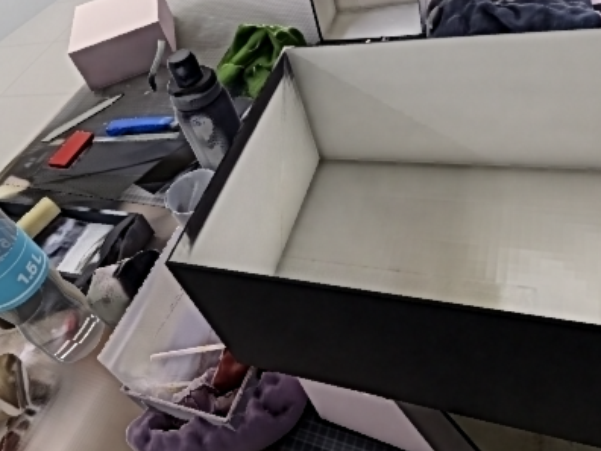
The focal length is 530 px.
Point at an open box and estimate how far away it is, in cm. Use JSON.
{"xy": [421, 242], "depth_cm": 38.0}
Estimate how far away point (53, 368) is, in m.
0.688
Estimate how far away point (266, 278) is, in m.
0.253
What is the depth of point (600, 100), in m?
0.339
